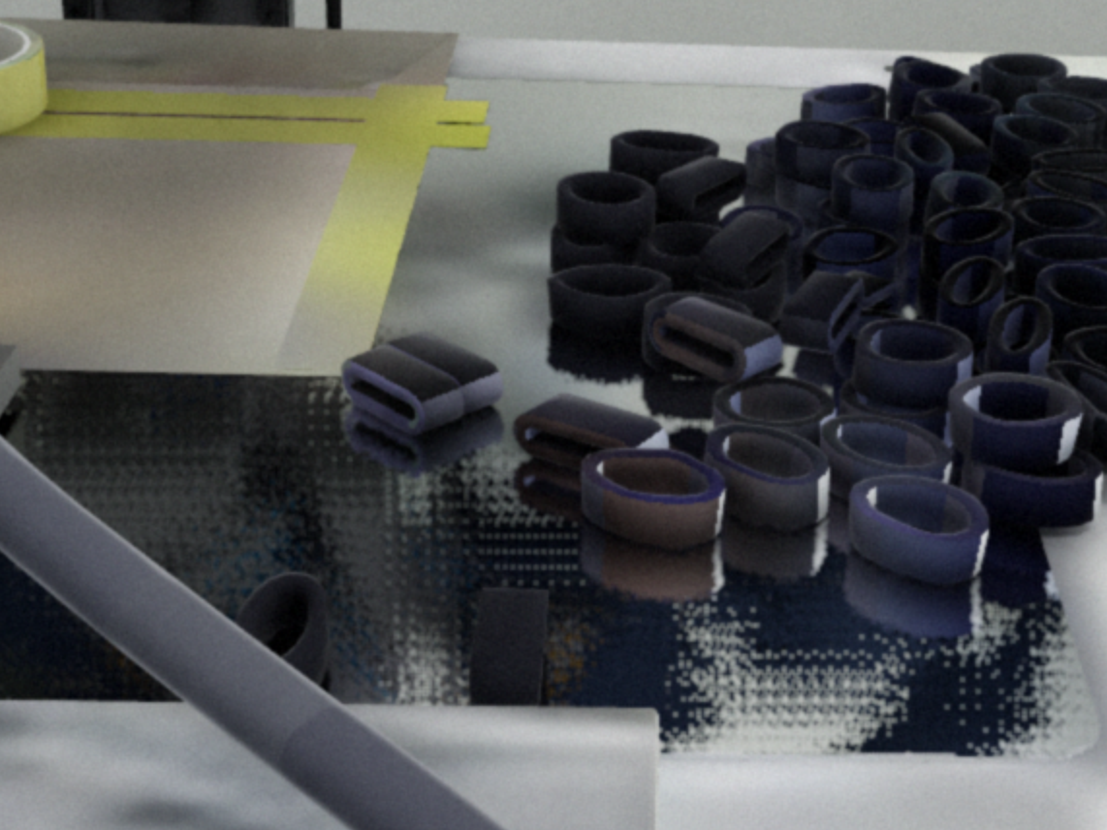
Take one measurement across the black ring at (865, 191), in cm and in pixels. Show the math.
Real size ≈ 2.7 cm
Edge pixels: (831, 190), (912, 190)
Size in pixels = 912 - 831 = 81 px
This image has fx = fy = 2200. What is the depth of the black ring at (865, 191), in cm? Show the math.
Depth = focal length × real size / size in pixels = 2200 × 2.7 / 81 = 73.3 cm
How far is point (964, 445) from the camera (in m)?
0.573
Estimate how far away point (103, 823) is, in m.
0.299
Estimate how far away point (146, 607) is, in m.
0.303
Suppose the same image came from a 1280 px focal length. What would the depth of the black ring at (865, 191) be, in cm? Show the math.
Depth = focal length × real size / size in pixels = 1280 × 2.7 / 81 = 42.7 cm
